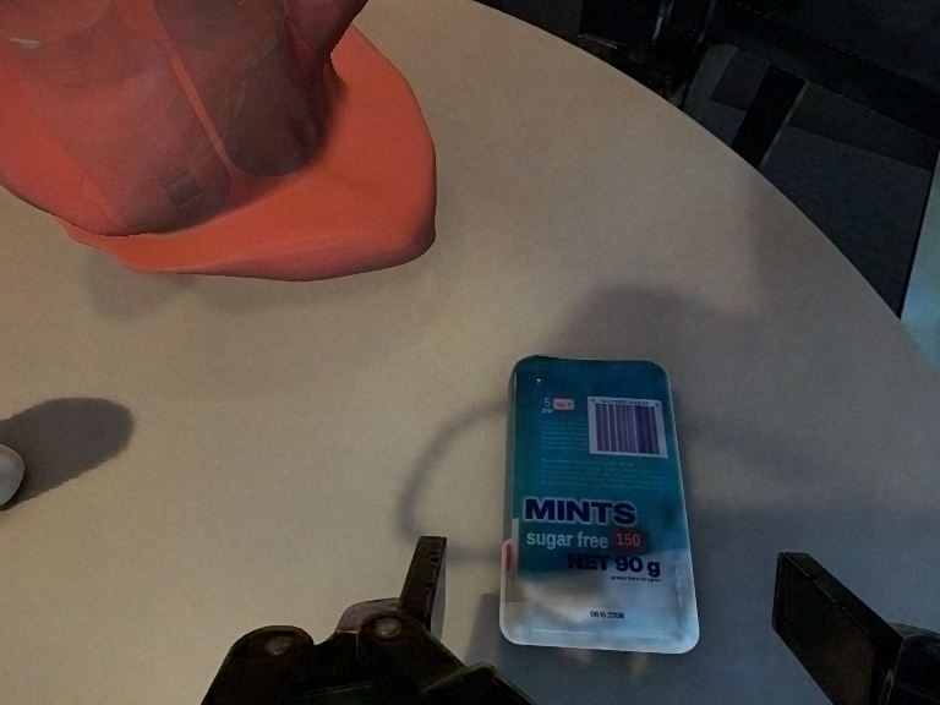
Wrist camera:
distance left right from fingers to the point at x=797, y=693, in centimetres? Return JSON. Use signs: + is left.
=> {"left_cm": -7.2}
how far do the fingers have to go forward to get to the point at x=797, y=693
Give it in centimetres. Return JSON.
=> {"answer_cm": 2.3}
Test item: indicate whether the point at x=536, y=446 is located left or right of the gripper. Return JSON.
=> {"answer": "left"}
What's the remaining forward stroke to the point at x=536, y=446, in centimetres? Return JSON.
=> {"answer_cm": 2.9}
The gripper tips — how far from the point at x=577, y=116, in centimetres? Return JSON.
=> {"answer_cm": 24.4}
